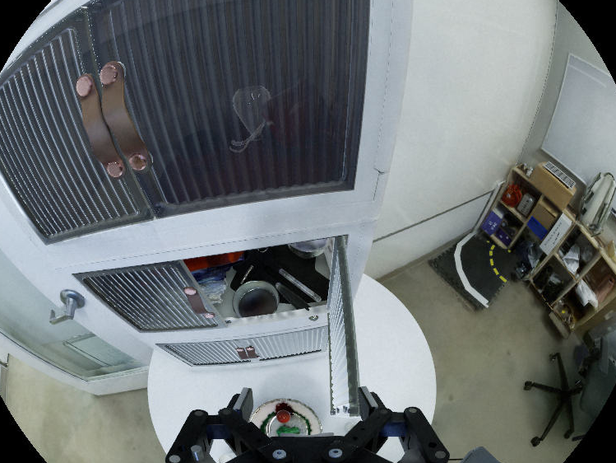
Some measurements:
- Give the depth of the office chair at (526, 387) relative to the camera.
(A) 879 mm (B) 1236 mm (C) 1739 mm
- A
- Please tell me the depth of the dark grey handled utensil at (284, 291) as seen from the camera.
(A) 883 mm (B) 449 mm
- B
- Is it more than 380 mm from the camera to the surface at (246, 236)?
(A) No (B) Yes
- A
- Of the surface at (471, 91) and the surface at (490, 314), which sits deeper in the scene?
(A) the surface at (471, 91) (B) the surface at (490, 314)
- B
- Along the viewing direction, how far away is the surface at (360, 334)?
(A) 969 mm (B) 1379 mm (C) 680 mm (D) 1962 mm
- C
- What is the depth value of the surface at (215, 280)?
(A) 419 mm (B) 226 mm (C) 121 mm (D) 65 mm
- A
